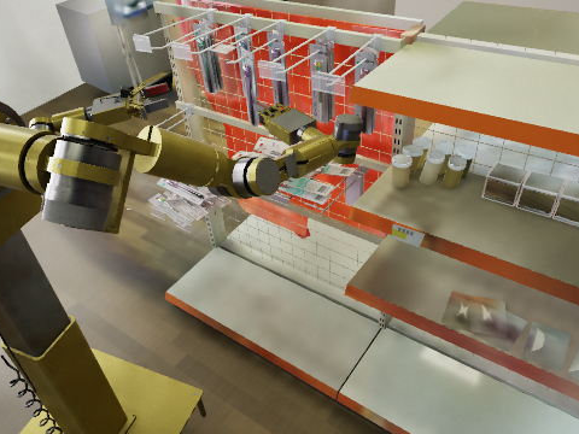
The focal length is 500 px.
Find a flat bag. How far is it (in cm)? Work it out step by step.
Pixel: (485, 314)
Edge pixels: (470, 316), (506, 316)
Size in pixels = 506 − 470 = 36 px
Actual size ≈ 9.3 cm
Distance from the camera = focal length × actual size / size in pixels = 500 × 9.3 / 36 = 129.2 cm
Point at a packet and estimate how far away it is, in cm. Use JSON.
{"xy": [183, 203], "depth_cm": 189.1}
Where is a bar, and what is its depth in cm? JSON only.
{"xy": [176, 10], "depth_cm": 164.2}
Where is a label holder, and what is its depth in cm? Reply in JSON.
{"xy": [335, 86], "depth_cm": 109.4}
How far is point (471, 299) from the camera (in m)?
1.399
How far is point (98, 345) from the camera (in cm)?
223.5
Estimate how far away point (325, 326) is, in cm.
202.8
